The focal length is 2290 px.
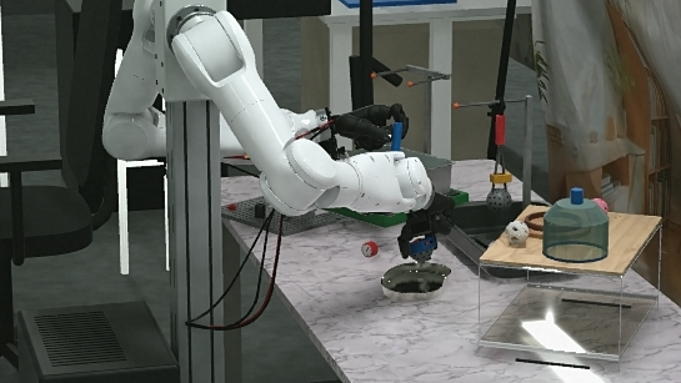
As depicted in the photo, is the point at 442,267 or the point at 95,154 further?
the point at 95,154

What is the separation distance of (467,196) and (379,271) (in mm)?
499

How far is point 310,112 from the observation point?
4.646 metres

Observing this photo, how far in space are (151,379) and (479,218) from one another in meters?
0.866

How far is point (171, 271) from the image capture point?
4431 mm

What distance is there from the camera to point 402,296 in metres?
4.331

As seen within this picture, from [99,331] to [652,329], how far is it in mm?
1074

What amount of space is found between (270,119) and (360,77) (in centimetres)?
142.8

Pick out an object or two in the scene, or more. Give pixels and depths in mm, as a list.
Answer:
- silver baking tin [405,281]: 4452 mm
- dome [562,231]: 3948 mm
- wooden topped shelf [574,323]: 3961 mm

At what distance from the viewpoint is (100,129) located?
5.627m

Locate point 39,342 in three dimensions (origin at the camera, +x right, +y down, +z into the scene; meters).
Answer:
(-0.577, 0.290, 4.387)

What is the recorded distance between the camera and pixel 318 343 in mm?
4137

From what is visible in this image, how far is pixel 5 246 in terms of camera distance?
18.493 feet

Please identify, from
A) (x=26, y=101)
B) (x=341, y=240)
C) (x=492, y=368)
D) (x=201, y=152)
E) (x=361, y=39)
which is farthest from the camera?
(x=26, y=101)

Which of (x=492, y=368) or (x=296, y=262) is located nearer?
(x=492, y=368)

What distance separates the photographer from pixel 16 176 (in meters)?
5.531

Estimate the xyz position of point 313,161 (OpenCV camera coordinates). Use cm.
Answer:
(-4.8, -5.2, 395.8)

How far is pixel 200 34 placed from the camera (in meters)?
4.053
